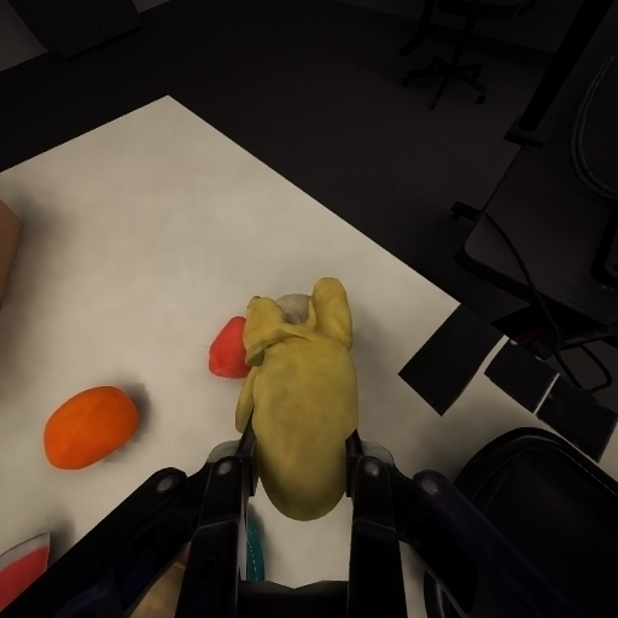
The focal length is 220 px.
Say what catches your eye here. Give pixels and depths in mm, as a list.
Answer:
- orange fruit toy (92, 417): 167 mm
- yellow toy (314, 398): 99 mm

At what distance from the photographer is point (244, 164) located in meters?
0.333

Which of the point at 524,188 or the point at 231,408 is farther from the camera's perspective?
the point at 524,188

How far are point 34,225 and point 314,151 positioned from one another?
165.6 cm

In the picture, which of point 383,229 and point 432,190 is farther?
point 432,190

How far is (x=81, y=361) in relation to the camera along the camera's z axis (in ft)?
0.735

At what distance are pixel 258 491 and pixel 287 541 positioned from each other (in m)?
0.038

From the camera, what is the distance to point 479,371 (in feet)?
0.688

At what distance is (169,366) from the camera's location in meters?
0.220

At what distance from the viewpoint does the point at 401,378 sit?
0.686ft

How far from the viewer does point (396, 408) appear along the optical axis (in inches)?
7.85

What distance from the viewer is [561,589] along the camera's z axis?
0.496 ft

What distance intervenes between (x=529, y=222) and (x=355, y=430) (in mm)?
324

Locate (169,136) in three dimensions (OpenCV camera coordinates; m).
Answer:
(-0.228, -0.282, 0.365)

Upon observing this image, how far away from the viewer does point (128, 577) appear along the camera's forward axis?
69 millimetres

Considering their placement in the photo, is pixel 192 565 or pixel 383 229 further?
pixel 383 229

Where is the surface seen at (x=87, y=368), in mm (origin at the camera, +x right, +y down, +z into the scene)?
(-220, 59, 221)

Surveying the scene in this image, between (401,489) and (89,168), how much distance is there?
1.737 feet
